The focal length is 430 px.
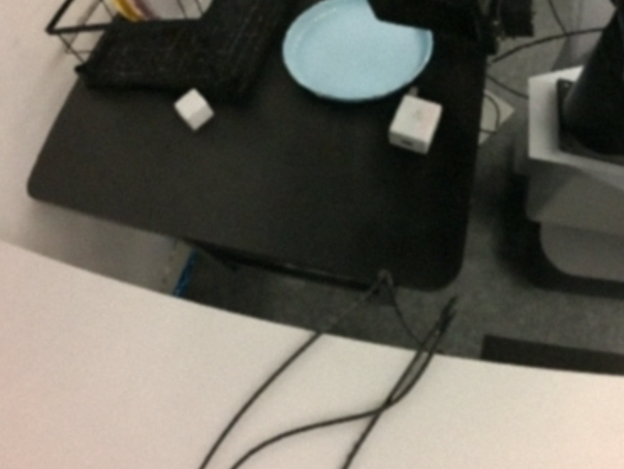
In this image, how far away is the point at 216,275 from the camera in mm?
1164

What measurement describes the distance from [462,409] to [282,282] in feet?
2.84

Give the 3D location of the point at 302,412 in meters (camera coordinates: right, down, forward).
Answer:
(-0.010, 0.133, 0.302)

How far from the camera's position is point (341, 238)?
0.43 m

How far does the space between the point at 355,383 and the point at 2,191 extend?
1.980 ft

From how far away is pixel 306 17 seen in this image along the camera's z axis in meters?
0.52

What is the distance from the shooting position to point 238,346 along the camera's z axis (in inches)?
12.84

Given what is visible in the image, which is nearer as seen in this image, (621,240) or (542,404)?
(542,404)

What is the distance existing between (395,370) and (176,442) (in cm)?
18.8

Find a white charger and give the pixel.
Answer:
[415, 117]

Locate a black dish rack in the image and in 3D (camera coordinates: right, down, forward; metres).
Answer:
[226, 27], at (-0.128, -0.284, 0.543)

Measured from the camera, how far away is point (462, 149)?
0.44 metres

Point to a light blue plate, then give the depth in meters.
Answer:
(346, 49), 0.503 meters

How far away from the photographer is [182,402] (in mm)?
320

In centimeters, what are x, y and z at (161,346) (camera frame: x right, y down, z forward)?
(-12.9, 9.2, 33.7)

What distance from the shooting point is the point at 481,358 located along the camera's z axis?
969 mm

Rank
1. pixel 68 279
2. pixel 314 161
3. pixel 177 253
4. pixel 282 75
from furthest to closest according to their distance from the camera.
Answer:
pixel 177 253 → pixel 282 75 → pixel 314 161 → pixel 68 279

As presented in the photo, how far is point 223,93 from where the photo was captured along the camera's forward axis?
500 millimetres

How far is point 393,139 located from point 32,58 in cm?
57.5

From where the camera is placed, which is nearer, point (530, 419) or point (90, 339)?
point (530, 419)
